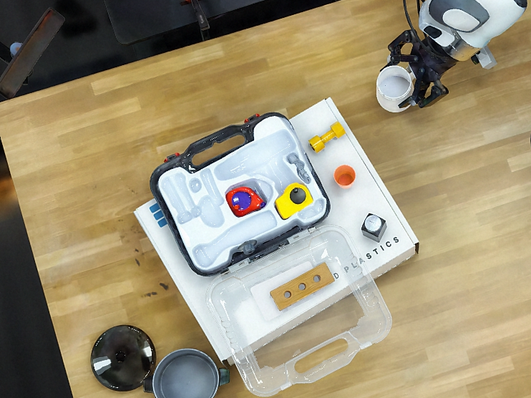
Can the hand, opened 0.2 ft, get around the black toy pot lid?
no
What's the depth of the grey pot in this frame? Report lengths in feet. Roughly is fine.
13 ft
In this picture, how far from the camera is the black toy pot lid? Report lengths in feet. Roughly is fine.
13 ft
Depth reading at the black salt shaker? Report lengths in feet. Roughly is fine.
13 ft
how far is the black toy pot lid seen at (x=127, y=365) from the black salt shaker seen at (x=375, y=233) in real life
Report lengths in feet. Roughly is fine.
2 ft
